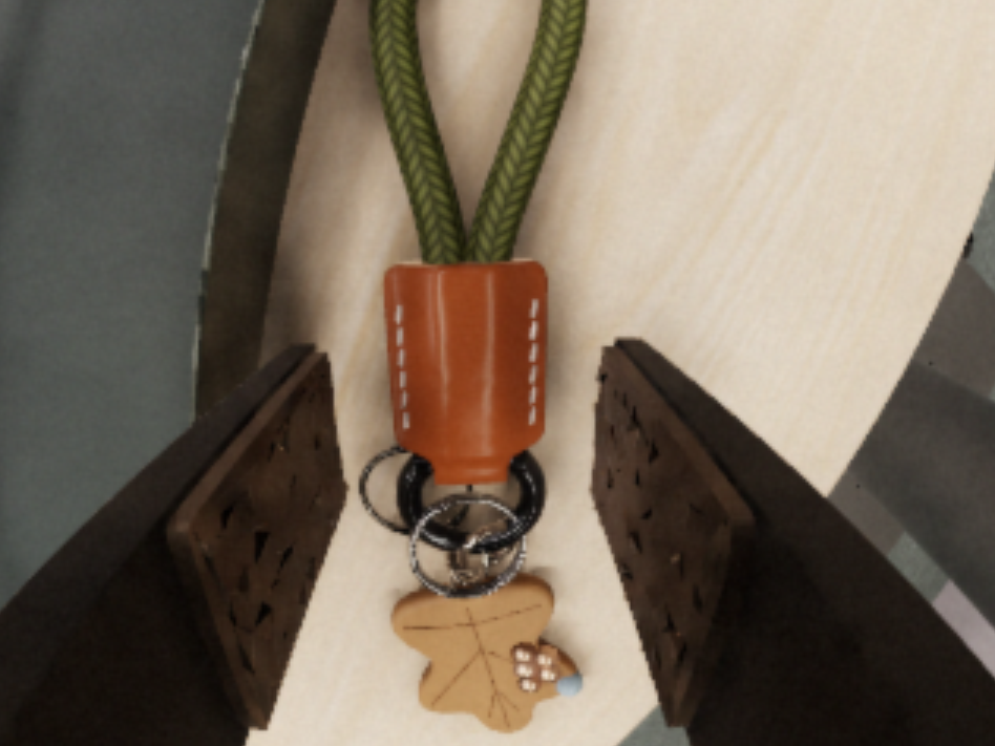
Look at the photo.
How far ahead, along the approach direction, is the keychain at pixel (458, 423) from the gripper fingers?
About 0.7cm

